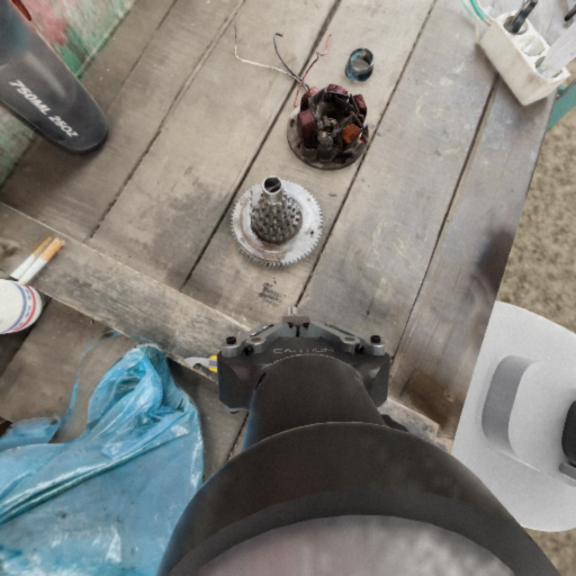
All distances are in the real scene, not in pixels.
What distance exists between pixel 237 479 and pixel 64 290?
0.341 m

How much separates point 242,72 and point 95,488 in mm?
558

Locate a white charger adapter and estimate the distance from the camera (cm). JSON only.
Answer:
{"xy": [559, 47], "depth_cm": 28.3}

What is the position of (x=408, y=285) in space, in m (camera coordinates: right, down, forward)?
(0.160, -0.004, 0.284)

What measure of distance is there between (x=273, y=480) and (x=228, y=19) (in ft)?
1.872

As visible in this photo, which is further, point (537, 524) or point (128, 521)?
point (537, 524)

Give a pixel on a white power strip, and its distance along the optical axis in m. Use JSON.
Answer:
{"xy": [518, 68], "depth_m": 0.318}

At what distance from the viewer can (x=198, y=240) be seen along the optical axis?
0.945 feet

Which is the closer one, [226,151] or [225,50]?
[226,151]

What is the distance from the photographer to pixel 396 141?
1.050 feet

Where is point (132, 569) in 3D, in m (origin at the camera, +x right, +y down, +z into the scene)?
(-0.138, 0.250, 0.191)

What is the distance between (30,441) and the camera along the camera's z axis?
9.37 inches

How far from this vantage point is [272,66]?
1.074ft

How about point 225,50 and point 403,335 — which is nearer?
point 403,335

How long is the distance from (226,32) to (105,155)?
27.9cm

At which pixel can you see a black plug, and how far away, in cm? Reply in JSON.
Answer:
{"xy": [529, 7], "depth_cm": 29.8}

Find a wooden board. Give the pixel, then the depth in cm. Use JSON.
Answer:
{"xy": [113, 288], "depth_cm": 25.8}

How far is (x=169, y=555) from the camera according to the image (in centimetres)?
3.2

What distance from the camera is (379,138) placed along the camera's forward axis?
0.320 meters

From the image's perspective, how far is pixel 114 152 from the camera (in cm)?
30.5

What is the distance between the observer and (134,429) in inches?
8.87

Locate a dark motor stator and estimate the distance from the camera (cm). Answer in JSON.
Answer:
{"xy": [325, 124], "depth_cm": 27.4}
